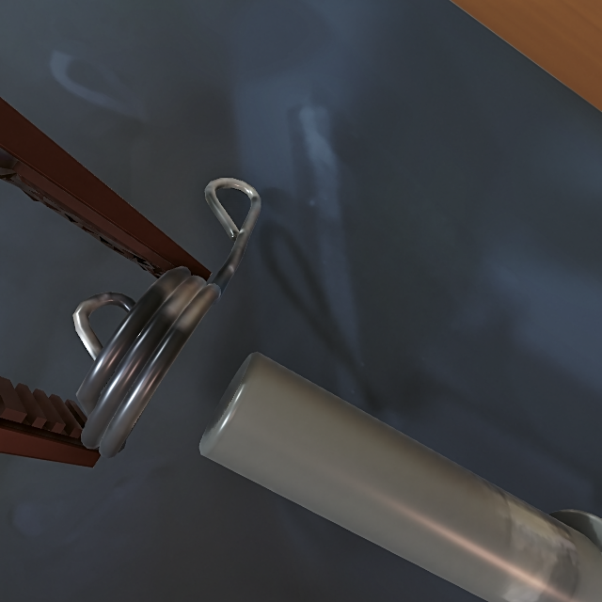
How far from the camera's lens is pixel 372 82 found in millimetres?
194

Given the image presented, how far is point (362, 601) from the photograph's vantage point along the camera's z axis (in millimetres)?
166

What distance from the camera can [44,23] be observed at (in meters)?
0.167

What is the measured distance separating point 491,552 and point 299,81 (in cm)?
18.6

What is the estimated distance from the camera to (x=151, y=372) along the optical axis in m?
0.074

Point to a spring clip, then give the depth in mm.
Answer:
[167,294], 82 mm

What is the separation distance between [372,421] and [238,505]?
0.088 m

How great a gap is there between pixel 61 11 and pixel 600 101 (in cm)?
26.3

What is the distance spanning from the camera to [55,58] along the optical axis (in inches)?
6.53

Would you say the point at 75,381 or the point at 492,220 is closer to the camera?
the point at 75,381

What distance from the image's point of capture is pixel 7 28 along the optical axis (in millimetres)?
163

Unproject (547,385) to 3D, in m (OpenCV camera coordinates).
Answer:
(0.115, 0.039, 0.195)

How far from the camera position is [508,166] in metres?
0.205

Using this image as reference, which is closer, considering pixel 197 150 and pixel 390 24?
pixel 197 150

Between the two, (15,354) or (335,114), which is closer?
(15,354)

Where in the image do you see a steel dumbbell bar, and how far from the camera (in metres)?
[313,430], 0.091 metres

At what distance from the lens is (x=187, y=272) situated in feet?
0.307

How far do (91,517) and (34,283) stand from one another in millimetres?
87

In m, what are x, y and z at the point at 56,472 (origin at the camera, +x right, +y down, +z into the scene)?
(-0.087, 0.061, 0.149)
